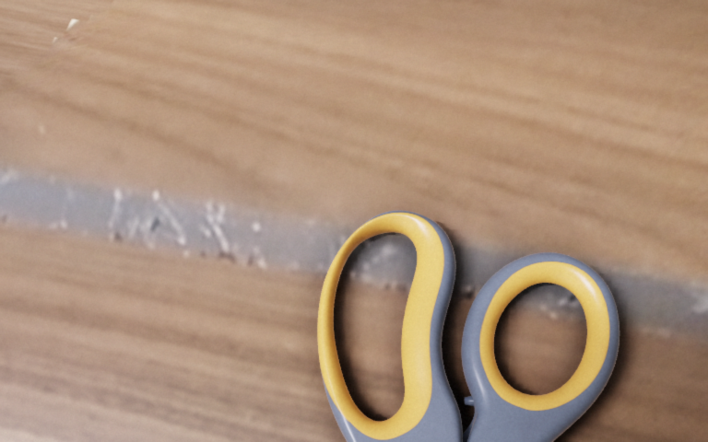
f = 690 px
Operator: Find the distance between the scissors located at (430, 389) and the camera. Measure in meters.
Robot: ~0.188 meters
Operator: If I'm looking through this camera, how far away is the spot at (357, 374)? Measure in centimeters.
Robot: ~20.4 centimeters
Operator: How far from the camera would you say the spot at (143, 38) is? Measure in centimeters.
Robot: ~26.1 centimeters
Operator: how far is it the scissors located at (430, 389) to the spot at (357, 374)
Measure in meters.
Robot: ~0.025 meters
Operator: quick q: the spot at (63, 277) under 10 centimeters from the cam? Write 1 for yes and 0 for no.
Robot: 0
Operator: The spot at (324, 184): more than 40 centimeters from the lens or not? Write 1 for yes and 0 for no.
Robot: 0
